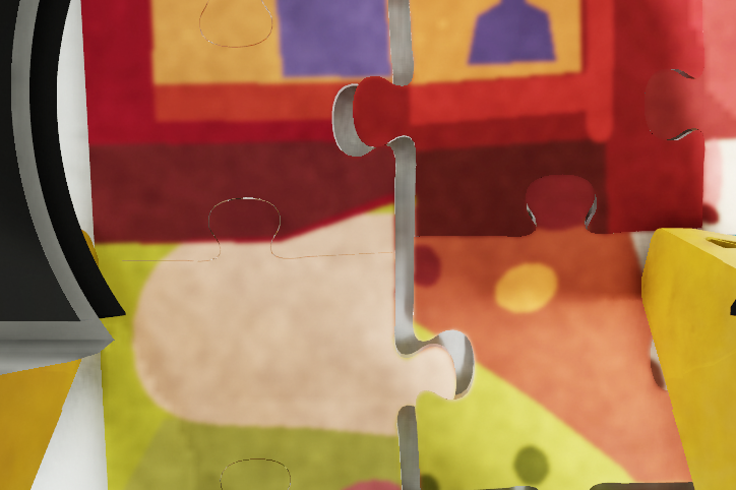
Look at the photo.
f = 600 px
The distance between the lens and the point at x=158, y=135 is 10 cm.
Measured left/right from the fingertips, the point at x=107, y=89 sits 4 cm left.
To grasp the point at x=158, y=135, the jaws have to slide left.
